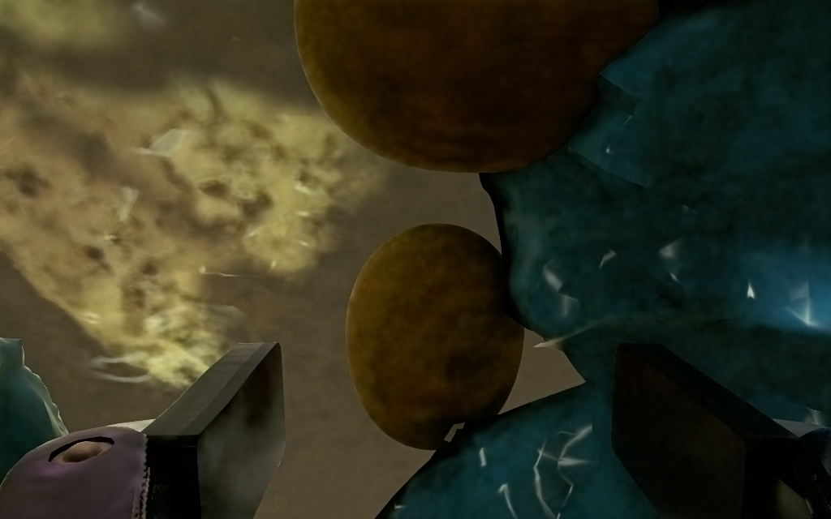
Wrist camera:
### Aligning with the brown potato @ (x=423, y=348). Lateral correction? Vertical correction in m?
0.004 metres left and 0.003 metres up.

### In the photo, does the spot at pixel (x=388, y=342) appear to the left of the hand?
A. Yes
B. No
A

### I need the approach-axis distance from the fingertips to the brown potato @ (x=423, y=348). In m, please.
0.013 metres.

